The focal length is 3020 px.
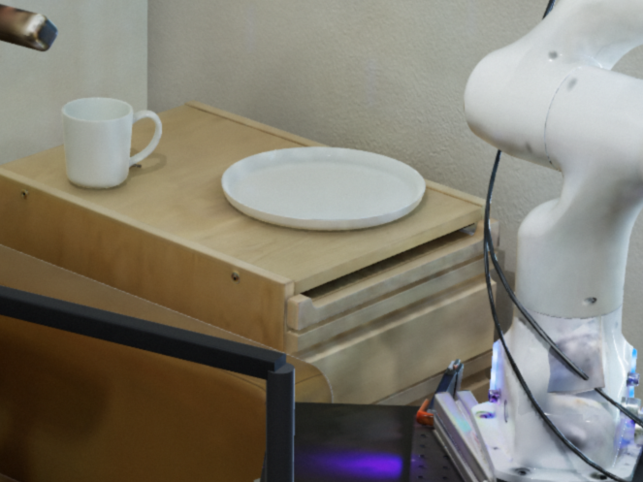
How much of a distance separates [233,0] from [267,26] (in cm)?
7.1

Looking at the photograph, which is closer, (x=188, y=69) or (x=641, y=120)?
(x=641, y=120)

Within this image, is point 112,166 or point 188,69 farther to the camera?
point 188,69

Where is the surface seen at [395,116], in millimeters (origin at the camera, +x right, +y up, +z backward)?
(101, 170, -4136)

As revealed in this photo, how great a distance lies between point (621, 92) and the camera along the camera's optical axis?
2929 millimetres

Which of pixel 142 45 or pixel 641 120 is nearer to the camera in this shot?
pixel 641 120

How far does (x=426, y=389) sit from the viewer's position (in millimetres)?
3892

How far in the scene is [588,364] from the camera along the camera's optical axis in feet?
9.850

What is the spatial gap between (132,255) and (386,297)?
328mm

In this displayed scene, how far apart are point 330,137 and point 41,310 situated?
5.336 ft

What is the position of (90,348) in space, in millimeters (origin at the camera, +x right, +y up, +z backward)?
(-278, -130, -3641)

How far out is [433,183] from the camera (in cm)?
397.4

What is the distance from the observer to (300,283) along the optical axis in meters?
3.672

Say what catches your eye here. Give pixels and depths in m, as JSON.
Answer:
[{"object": "white mug", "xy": [90, 143], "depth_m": 3.887}, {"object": "white plate", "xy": [393, 189], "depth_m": 3.939}]

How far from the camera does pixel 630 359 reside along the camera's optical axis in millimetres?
3091

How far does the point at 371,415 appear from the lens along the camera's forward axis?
130.24 inches

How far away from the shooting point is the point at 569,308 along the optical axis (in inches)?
118.93

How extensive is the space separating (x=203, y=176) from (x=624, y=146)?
1.161 m
